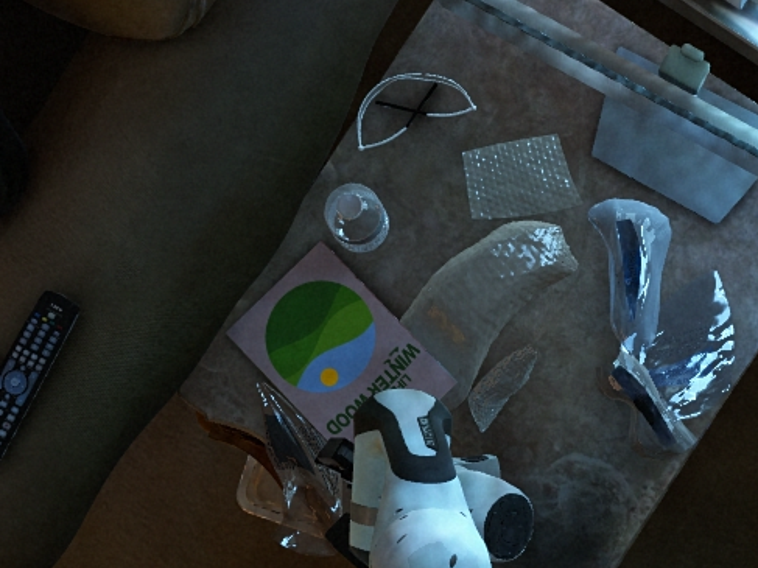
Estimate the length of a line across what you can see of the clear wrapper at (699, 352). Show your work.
Physical span ~ 12.5 cm
Edge pixels: (667, 300), (724, 393)
Apparent span = sqrt((724 - 667)**2 + (393 - 300)**2) = 109 px
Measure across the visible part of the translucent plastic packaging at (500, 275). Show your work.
Physical span ~ 19.9 cm
Edge pixels: (432, 355), (547, 222)
Apparent span = sqrt((547 - 432)**2 + (355 - 222)**2) = 176 px
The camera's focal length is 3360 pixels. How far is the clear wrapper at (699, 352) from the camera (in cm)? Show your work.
Distance from the camera = focal length * physical span / apparent span = 3360 * 12.5 / 109 = 385.3 cm
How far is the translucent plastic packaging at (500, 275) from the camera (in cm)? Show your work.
Distance from the camera = focal length * physical span / apparent span = 3360 * 19.9 / 176 = 379.9 cm
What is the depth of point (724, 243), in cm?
385.1
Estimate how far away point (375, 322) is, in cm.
381.7
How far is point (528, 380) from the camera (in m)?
3.83
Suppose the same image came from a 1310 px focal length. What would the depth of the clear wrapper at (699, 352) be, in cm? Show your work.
Distance from the camera = focal length * physical span / apparent span = 1310 * 12.5 / 109 = 150.2 cm
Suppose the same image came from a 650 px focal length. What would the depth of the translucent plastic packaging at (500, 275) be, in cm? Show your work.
Distance from the camera = focal length * physical span / apparent span = 650 * 19.9 / 176 = 73.5 cm
